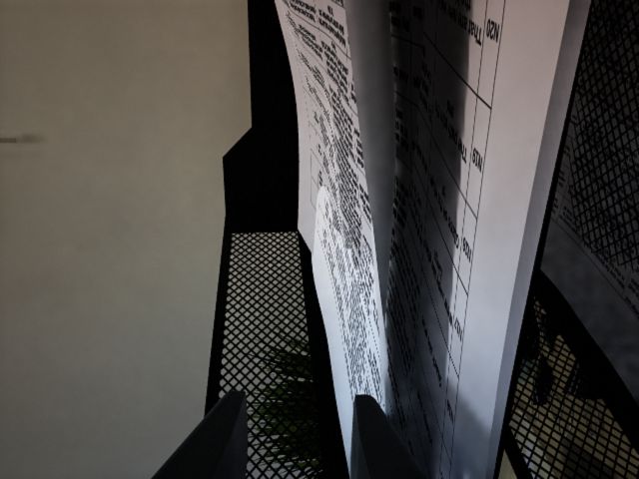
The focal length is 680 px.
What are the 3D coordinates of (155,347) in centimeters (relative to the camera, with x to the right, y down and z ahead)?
(-15.1, 10.0, 62.7)

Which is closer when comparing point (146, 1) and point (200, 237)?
point (146, 1)

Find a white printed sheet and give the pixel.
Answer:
(365, 40)

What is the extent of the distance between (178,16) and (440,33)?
44.6 centimetres

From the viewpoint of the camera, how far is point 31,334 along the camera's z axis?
61.1 cm

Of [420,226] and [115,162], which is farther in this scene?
[115,162]

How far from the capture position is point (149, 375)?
638 mm

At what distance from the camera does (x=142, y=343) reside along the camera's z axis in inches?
24.57

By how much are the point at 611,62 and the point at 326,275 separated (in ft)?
0.535

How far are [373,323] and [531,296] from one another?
10.3 cm

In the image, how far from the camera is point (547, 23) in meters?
0.069

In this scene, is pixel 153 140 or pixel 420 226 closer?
pixel 420 226

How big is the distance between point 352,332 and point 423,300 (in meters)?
0.114

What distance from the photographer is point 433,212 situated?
0.121 metres

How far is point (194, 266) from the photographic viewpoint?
59.8 centimetres

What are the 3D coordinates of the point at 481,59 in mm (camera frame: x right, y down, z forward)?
(21, -23, 87)

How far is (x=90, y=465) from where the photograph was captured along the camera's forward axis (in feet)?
2.209

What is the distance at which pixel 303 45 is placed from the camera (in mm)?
268
